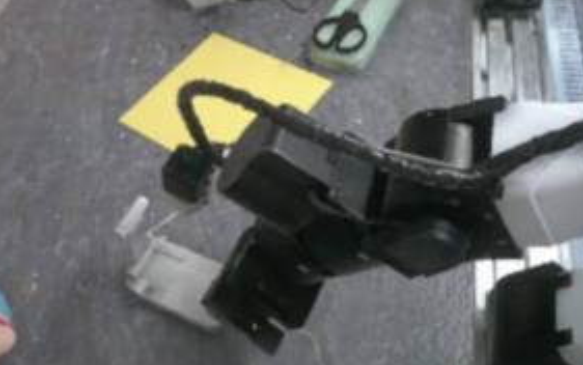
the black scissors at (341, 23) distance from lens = 0.86 m
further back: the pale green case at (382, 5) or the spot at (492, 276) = the pale green case at (382, 5)
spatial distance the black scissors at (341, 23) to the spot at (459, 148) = 0.52 m
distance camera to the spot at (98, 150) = 0.80 m
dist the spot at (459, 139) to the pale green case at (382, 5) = 0.56 m
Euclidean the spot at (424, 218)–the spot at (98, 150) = 0.54 m
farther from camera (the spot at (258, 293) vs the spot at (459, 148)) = the spot at (258, 293)
